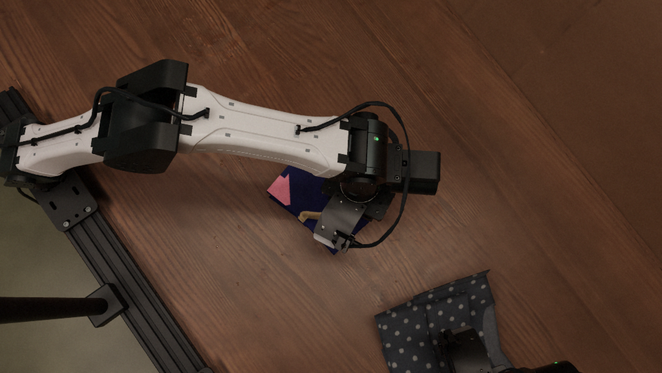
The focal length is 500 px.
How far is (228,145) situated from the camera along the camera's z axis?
19.76 inches

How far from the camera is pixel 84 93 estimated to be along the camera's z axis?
85.5 centimetres

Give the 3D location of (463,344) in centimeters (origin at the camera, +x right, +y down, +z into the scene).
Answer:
(19.3, 23.0, 72.2)

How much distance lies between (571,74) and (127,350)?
135.4cm

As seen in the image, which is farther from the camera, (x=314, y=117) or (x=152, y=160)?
(x=314, y=117)

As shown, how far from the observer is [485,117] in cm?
92.6

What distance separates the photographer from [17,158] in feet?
2.12

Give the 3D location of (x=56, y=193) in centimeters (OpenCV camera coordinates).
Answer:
(-43.5, 1.1, 78.7)

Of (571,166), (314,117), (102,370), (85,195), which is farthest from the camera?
(102,370)

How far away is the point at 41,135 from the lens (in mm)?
621

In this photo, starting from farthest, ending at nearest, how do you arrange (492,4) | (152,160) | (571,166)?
(571,166)
(492,4)
(152,160)

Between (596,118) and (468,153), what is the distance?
0.701 ft

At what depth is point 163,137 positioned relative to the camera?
1.516ft

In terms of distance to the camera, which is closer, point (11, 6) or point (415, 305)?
point (415, 305)

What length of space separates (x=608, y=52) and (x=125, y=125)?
669 millimetres

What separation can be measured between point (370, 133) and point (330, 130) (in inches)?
1.96

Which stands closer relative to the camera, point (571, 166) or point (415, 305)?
point (415, 305)

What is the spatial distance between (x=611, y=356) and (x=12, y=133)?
999 mm

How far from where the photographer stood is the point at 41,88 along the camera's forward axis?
0.85 m

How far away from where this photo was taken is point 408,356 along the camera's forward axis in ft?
2.67

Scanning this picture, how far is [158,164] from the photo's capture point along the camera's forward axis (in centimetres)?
51.9

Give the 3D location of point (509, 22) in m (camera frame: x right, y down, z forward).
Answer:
(0.309, -0.283, 0.862)

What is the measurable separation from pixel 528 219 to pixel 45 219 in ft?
4.48
